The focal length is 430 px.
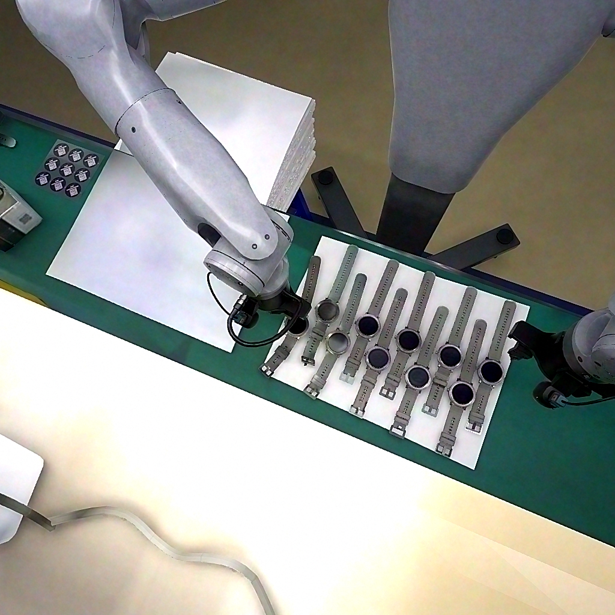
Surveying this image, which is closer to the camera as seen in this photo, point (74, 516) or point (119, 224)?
point (74, 516)

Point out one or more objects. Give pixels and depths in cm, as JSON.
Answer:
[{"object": "white mat", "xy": [441, 294], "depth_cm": 83.3}, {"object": "grey watch", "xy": [413, 374], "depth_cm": 78.1}, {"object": "white box", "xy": [15, 226], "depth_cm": 87.7}]

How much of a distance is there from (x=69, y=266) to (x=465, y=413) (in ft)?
2.694

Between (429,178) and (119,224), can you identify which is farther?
(119,224)

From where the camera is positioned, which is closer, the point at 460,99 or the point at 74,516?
the point at 74,516

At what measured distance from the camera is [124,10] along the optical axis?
46.0cm

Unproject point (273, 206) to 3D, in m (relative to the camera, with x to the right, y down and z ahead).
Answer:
(-0.086, -0.255, 1.098)

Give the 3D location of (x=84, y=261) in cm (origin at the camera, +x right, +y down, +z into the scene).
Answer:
(-45.5, -9.4, 88.5)

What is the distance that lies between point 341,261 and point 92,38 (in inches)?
21.28

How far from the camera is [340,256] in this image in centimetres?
86.4

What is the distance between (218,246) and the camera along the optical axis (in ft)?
1.645

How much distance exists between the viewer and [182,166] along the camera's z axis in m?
0.460

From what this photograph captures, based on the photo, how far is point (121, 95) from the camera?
1.506ft

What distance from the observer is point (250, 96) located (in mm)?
1052

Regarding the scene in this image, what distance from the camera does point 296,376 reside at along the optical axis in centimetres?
80.3

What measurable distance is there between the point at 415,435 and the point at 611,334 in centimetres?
42.6

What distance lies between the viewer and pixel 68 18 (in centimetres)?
43.0

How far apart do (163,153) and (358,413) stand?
0.537 meters
